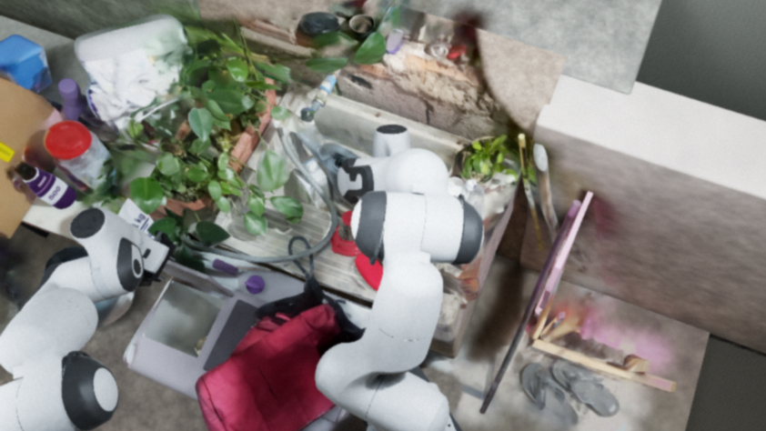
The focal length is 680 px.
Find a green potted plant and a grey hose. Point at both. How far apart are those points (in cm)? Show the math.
Green potted plant: at (196, 146), depth ≈ 156.1 cm
Grey hose: at (298, 256), depth ≈ 169.5 cm
Gap across the image ≈ 33.2 cm
Depth gap = 169.5 − 156.1 = 13.4 cm
Total distance = √(gap across the image² + depth gap²) = √(33.2² + 13.4²) = 35.8 cm
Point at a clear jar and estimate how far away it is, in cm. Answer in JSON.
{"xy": [91, 176], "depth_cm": 189.9}
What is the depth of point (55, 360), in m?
1.034
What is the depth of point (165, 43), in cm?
178.7
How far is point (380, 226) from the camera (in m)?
1.063
